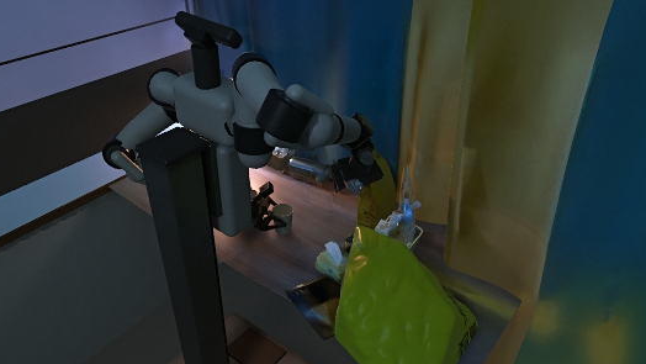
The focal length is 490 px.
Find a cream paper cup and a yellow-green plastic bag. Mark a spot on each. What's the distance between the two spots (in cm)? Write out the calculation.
Cream paper cup: pixel (287, 210), depth ≈ 164.3 cm
Yellow-green plastic bag: pixel (377, 301), depth ≈ 121.3 cm
Gap across the image ≈ 35.7 cm
Depth gap = 164.3 − 121.3 = 43.0 cm
Distance = √(gap across the image² + depth gap²) = √(35.7² + 43.0²) = 55.9 cm
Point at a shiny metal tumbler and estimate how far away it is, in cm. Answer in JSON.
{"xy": [310, 169], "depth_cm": 186.7}
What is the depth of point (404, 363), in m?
1.188
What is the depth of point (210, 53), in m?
1.085
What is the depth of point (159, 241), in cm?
129.4
